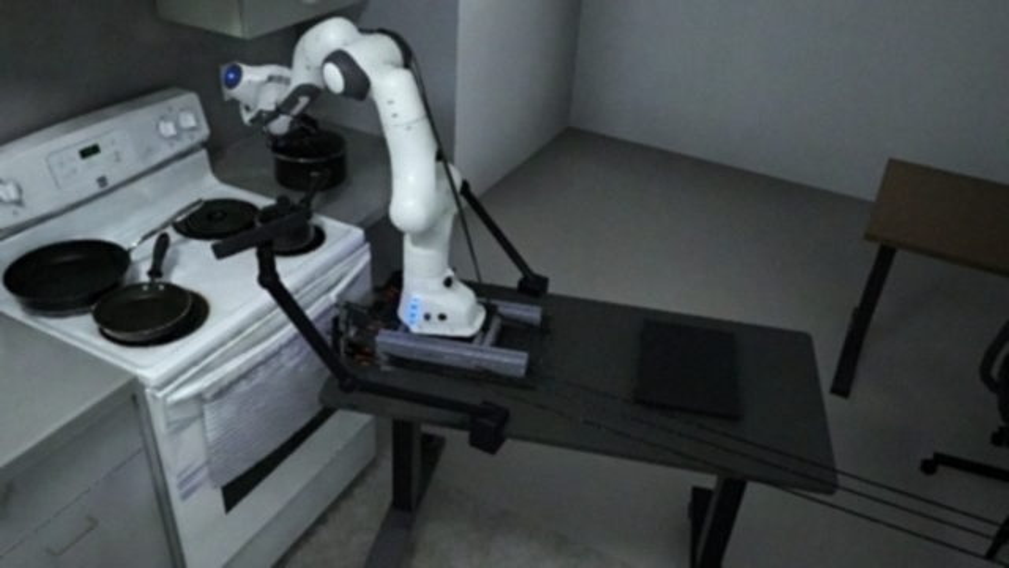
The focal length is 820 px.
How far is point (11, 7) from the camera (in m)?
1.902
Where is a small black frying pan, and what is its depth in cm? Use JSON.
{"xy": [148, 303], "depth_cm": 190.7}
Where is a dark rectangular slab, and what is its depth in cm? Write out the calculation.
Location: (699, 376)
Opposite edges: (636, 361), (737, 377)
Apparent size = √((737 - 636)² + (377 - 361)²) = 102 px
True size ≈ 25.0 cm
Distance = focal length × true size / apparent size = 820 × 25.0 / 102 = 201.0 cm
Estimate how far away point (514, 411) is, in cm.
193.8
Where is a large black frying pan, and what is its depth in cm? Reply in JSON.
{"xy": [37, 276], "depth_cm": 197.0}
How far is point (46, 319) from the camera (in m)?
1.861
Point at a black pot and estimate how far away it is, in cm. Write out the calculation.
Location: (290, 179)
Opposite edges: (272, 174), (348, 169)
Apparent size = √((348 - 272)² + (174 - 169)²) = 76 px
True size ≈ 21.9 cm
Distance = focal length × true size / apparent size = 820 × 21.9 / 76 = 236.3 cm
